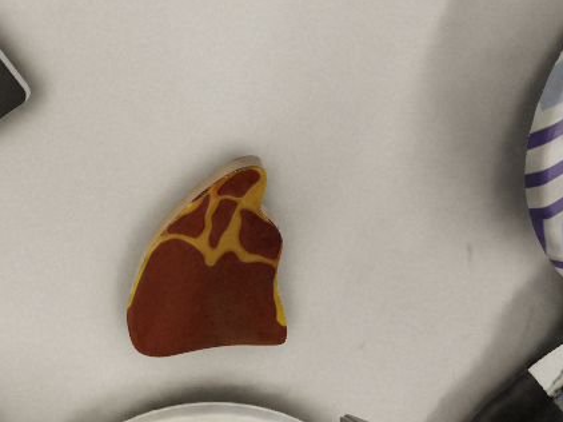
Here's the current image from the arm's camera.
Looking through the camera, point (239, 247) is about twenty centimetres away.
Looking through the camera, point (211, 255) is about twenty centimetres away.
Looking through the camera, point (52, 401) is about twenty-four centimetres away.
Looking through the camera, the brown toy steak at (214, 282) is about twenty-one centimetres away.
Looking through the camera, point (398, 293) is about twenty-four centimetres away.
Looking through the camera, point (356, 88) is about nineteen centimetres away.
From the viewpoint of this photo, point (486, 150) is twenty-one centimetres away.
